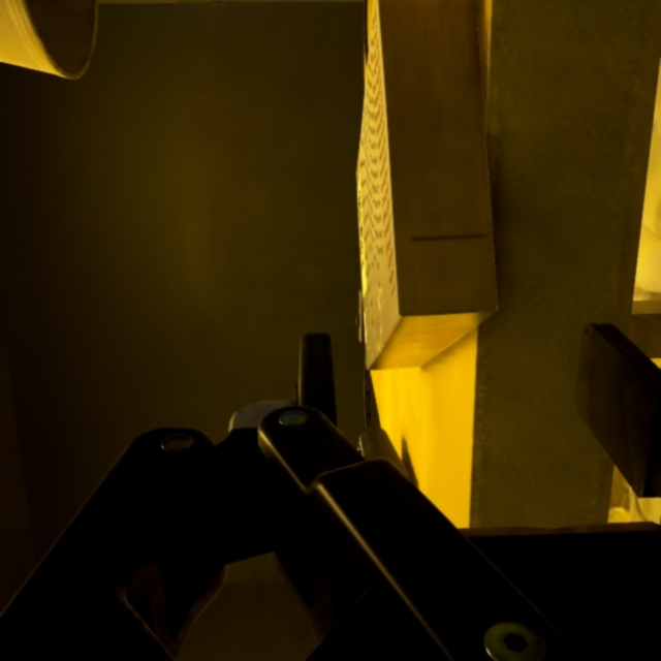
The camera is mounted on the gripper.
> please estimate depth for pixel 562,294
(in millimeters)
228mm.
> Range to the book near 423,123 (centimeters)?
Its depth is about 21.1cm.
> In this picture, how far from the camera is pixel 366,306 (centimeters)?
Roughly 35.3cm.
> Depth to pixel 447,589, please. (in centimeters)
It's roughly 7.7cm from the lens.
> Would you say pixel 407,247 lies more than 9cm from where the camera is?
yes
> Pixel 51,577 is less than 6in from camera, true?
yes
